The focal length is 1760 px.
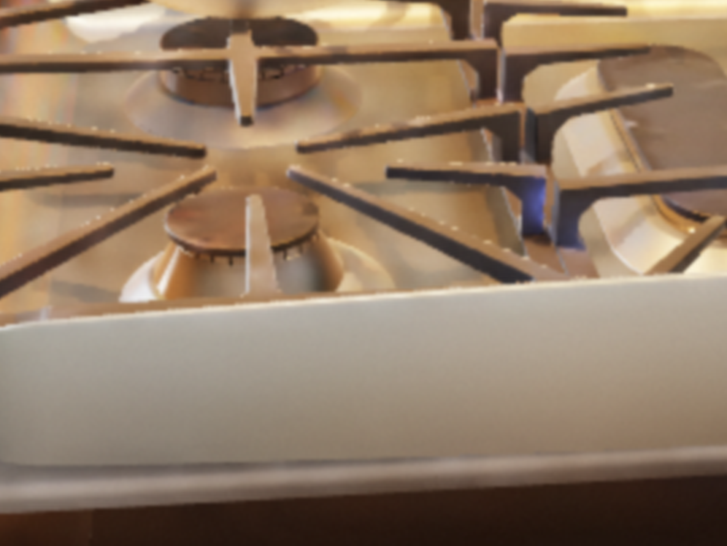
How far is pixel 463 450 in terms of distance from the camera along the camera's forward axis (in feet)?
2.146

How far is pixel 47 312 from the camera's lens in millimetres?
675

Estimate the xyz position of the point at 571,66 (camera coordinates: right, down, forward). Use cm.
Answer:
(12.6, -12.5, 107.4)

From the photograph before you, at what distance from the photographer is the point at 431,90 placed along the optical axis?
3.422 ft

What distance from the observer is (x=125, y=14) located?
1.125 metres

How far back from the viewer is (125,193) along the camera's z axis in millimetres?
930

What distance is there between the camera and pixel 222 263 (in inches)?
31.17

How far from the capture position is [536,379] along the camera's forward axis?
25.29 inches

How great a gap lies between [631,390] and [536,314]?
0.160 feet

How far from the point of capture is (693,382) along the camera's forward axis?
647 millimetres

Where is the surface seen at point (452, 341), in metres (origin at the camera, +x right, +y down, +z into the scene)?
(0.032, 0.025, 0.634)

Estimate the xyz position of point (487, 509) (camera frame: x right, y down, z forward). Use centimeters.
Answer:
(5.0, 9.5, 70.3)

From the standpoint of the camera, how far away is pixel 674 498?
2.323 feet
